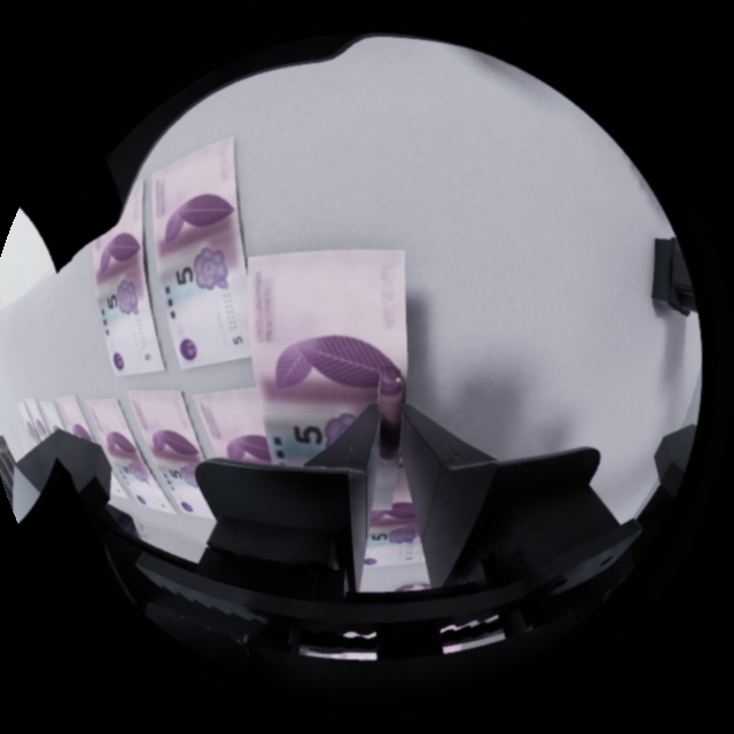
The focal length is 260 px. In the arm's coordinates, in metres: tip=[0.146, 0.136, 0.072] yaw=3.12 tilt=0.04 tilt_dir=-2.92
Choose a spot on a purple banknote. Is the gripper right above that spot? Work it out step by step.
Purple banknote: at (212, 296)
Going straight down, the gripper lands at: (378, 378)
Offset right in the picture ≈ -0.095 m
Offset up in the picture ≈ 0.052 m
Picture right, in the arm's axes = (cos(yaw), sin(yaw)) = (cos(3.12), sin(3.12)) = (-1.000, 0.022)
Picture up, in the arm's axes = (-sin(yaw), cos(yaw)) = (-0.022, -1.000)
Move = offset right × picture right + offset up × picture up = -0.095 × (-1.000, 0.022) + 0.052 × (-0.022, -1.000) = (0.094, -0.054) m
Target = tip + move = (0.146, 0.136) + (0.094, -0.054) = (0.240, 0.082) m
Length of the move = √(0.094² + (-0.054)²) = 0.108 m
Lined up (within 0.02 m)? 0.108 ≥ 0.02, so no
